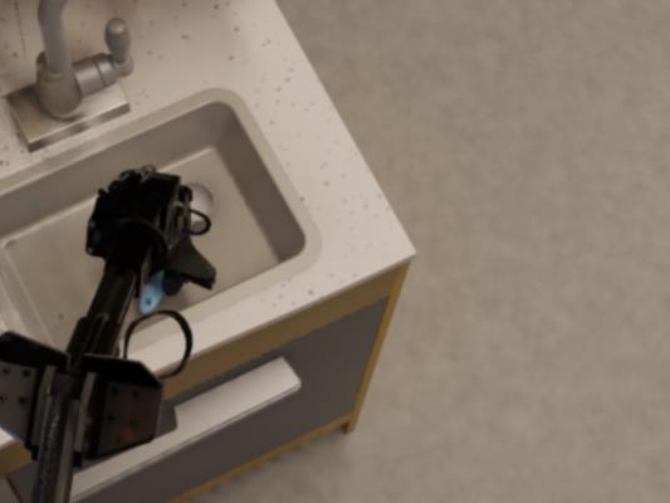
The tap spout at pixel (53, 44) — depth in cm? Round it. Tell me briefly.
117 cm from the camera.
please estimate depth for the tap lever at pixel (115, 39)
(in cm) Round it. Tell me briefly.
The camera is 121 cm from the tap lever at pixel (115, 39).
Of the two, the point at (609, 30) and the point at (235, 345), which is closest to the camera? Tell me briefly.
The point at (235, 345) is nearer.
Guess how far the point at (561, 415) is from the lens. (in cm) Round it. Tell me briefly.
Looks like 185 cm.
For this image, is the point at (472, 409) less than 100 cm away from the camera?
No
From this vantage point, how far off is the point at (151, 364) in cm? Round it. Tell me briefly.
The depth is 121 cm.
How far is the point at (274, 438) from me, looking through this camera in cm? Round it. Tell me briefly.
Approximately 165 cm.
